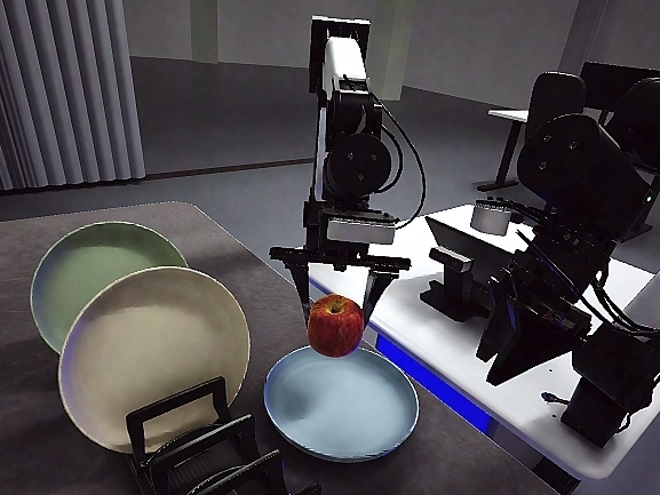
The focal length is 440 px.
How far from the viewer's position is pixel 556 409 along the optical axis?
586 millimetres

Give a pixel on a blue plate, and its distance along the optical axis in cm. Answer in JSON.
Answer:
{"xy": [348, 418], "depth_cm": 53.0}

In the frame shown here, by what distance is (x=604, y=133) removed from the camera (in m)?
0.308

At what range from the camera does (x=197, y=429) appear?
1.528ft

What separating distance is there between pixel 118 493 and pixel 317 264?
1.865 feet

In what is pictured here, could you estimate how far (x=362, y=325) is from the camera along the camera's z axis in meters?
0.508

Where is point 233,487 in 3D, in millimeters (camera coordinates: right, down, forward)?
(-84, 210, 367)

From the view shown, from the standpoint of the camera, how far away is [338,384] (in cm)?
58.4

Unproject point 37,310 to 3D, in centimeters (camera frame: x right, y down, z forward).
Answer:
(-34.7, 7.6, 51.8)

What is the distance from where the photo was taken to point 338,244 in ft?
1.622

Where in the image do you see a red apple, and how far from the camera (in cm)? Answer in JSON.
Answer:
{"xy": [338, 320], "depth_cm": 48.9}

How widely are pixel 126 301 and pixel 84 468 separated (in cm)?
17.8

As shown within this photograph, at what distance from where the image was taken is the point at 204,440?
397 mm

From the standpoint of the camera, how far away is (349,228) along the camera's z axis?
441mm

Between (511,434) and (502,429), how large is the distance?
88 millimetres

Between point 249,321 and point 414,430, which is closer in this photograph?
point 414,430

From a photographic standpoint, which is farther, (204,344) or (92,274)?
(92,274)

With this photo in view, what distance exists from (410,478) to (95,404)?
341mm

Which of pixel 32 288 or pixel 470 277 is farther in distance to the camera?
pixel 470 277
